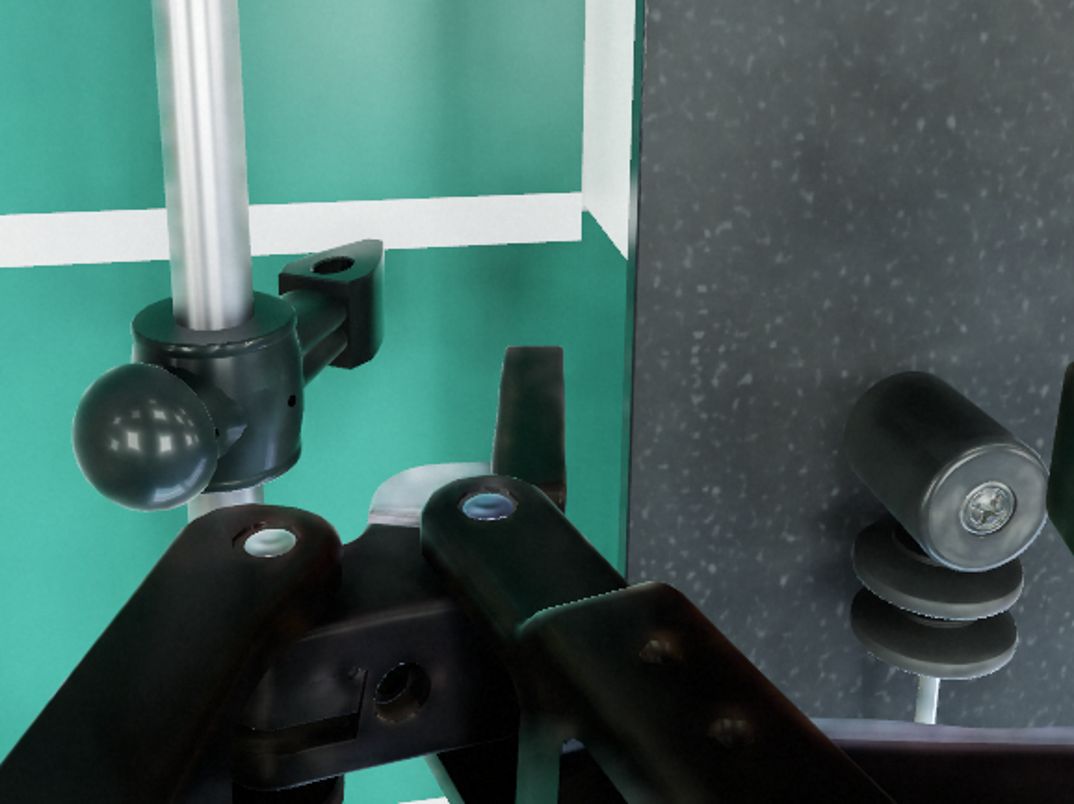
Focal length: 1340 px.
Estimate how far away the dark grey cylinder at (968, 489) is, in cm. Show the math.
Actual span ≈ 4.1 cm
Edge pixels: (868, 390), (1026, 547)
Span in the image = √((1026 - 868)² + (547 - 390)²) = 223 px
Depth = focal length · actual span / span in the image = 1340 · 4.1 / 223 = 24.6 cm
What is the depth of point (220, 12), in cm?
25.0
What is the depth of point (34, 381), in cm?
34.5
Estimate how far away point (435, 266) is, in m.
0.359
